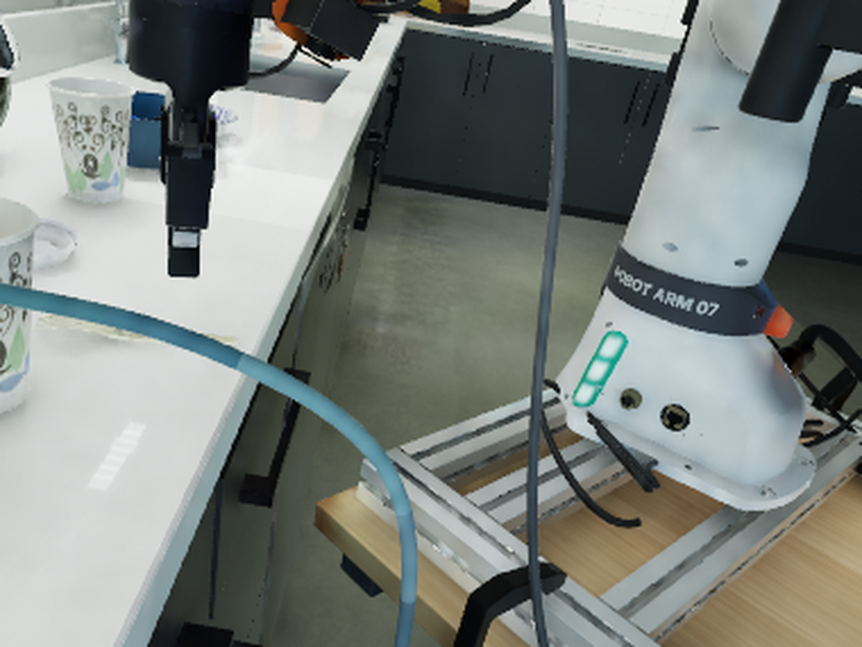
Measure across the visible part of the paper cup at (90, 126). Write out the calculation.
True size: about 13.6 cm
Edges: (90, 77), (90, 202)
Apparent size = 202 - 77 = 125 px
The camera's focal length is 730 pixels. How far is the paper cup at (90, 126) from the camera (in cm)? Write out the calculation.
Distance = focal length * true size / apparent size = 730 * 13.6 / 125 = 79.4 cm
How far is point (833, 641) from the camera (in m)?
0.533
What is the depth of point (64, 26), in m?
1.384
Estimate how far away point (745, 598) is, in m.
0.559
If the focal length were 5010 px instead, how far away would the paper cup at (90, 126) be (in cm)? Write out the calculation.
Distance = focal length * true size / apparent size = 5010 * 13.6 / 125 = 545.1 cm
